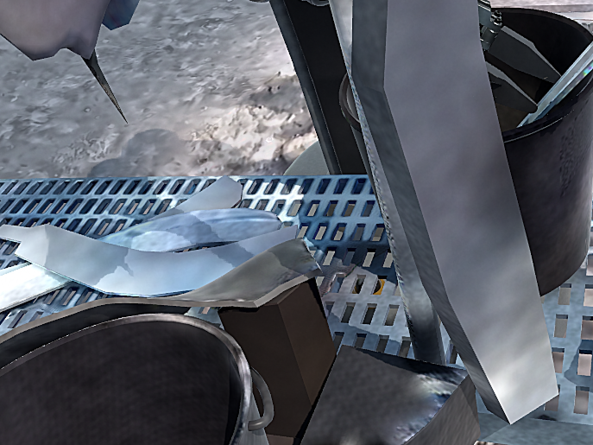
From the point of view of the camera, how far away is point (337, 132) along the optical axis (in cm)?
132.5

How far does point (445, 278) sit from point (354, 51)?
145 mm

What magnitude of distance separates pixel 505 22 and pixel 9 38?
1.371 feet

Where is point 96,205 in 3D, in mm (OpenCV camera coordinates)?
(-227, -19, 995)

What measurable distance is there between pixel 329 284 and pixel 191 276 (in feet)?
0.446

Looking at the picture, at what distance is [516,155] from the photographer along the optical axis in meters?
0.604

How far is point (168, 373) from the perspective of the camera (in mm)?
610

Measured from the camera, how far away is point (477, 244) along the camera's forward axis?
1.520 ft

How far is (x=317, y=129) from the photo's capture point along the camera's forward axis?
1348 millimetres

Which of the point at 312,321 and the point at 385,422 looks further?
the point at 312,321

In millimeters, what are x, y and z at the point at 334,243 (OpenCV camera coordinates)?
(36, 20, 833)

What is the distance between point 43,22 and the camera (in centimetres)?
49.4

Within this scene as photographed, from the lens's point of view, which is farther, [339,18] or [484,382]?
[484,382]

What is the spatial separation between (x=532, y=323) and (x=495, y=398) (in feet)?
0.196

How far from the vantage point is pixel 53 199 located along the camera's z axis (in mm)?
1029

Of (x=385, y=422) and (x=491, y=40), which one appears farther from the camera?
(x=491, y=40)

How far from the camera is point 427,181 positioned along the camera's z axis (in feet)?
1.361
